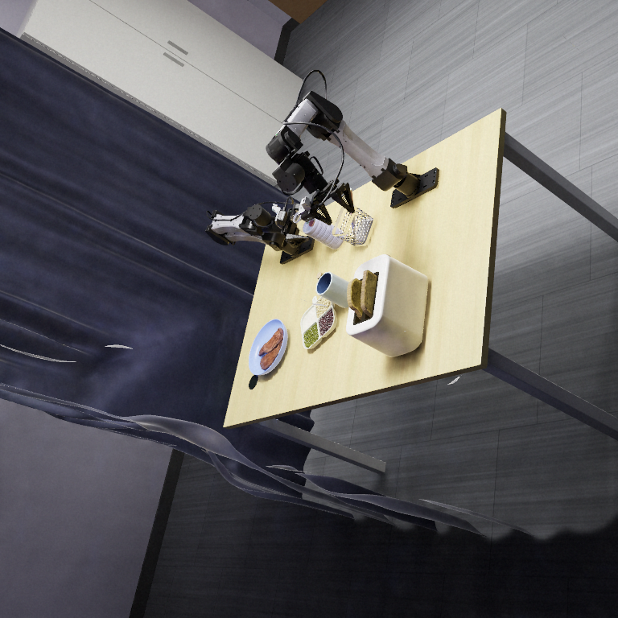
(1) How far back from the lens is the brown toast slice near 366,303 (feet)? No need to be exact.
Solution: 7 feet
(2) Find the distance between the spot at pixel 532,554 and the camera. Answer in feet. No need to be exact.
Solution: 8 feet
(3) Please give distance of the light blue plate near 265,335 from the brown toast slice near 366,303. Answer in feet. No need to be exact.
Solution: 3 feet
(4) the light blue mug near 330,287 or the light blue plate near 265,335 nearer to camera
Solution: The light blue mug
